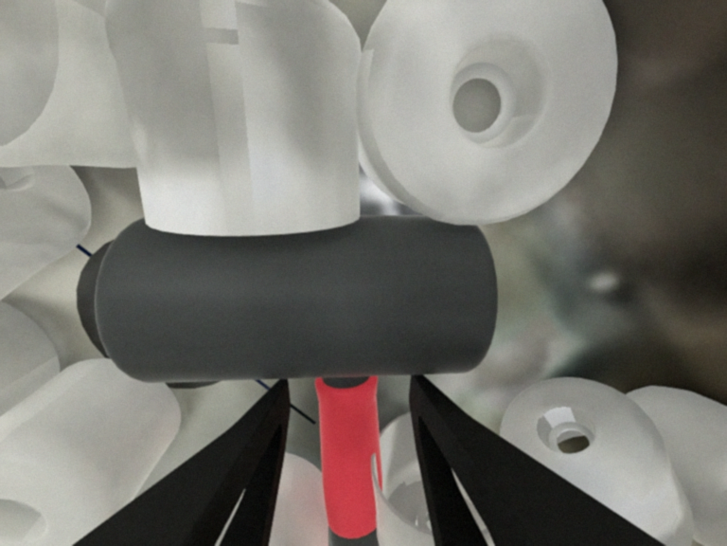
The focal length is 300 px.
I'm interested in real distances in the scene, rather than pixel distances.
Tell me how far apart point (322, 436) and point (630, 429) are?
118 millimetres

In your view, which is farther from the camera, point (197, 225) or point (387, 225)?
point (387, 225)

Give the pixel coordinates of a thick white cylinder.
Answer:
(504, 40)

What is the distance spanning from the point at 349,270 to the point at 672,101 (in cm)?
7.9

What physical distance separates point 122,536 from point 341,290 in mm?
56

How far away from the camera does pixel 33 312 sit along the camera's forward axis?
12.7 centimetres

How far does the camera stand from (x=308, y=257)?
0.078 metres

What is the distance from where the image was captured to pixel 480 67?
7.1 centimetres

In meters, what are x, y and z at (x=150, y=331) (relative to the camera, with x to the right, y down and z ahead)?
(-0.052, 0.014, 0.074)

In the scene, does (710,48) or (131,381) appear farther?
(131,381)

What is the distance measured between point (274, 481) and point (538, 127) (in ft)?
0.387

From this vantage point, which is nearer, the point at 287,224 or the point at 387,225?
the point at 287,224

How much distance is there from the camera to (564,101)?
6.5 cm

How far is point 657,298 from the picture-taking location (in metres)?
0.117

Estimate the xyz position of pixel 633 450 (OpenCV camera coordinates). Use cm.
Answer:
(9.4, 6.2, 10.6)

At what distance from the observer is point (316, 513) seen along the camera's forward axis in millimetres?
140

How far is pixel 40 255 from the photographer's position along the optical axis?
8.5 cm

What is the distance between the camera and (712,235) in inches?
3.21
